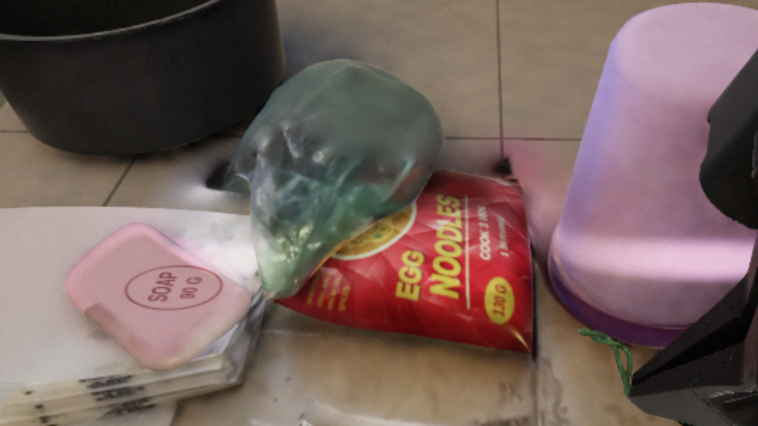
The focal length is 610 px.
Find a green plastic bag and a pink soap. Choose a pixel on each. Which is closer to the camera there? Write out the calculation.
Green plastic bag: at (338, 180), depth ≈ 36.6 cm
Pink soap: at (145, 317), depth ≈ 33.1 cm
Compare the depths: 33.1 < 36.6
Answer: pink soap
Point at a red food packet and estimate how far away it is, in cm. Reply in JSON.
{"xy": [478, 232], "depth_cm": 36.8}
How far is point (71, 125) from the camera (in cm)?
46.3
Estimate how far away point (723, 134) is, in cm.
13.8
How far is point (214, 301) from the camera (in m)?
0.34
